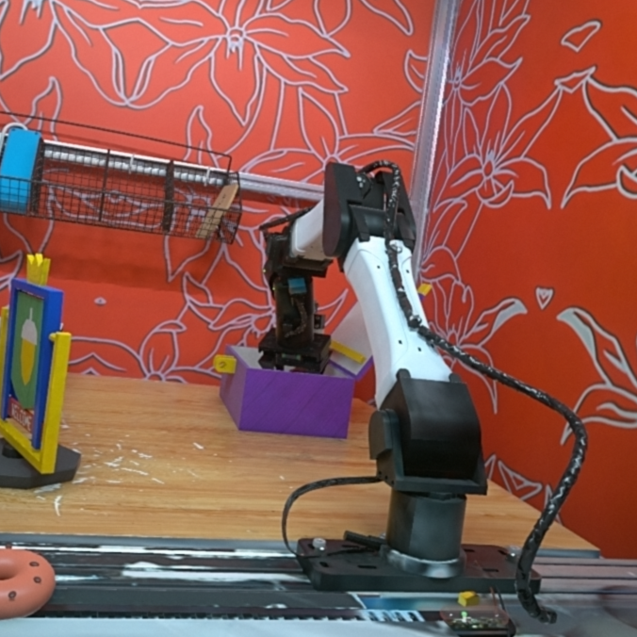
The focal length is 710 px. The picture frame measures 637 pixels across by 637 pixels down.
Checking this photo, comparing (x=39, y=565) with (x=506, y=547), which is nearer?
(x=39, y=565)

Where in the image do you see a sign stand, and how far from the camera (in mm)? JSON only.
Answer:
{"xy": [6, 453], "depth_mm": 716}

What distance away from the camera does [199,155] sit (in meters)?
1.302

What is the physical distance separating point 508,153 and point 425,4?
450mm

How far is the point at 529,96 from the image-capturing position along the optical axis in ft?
3.619

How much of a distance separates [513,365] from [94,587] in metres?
0.735

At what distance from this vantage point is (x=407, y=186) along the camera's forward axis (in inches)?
56.34

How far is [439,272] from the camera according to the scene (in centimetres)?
133.4

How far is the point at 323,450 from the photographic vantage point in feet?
3.219

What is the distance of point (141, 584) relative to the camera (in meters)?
0.533

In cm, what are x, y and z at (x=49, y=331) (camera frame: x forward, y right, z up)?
(67.0, -25.5, -1.2)

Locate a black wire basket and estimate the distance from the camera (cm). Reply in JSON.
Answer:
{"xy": [166, 225], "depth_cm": 120.7}

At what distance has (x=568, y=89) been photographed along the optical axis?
1008 millimetres

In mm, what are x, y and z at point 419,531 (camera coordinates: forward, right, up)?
(595, 82, -173)

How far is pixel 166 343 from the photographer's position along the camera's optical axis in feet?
4.353

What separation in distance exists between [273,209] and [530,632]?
3.101 ft

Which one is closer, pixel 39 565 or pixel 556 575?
pixel 39 565

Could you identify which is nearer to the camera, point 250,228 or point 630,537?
point 630,537

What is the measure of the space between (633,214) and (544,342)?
22.7cm
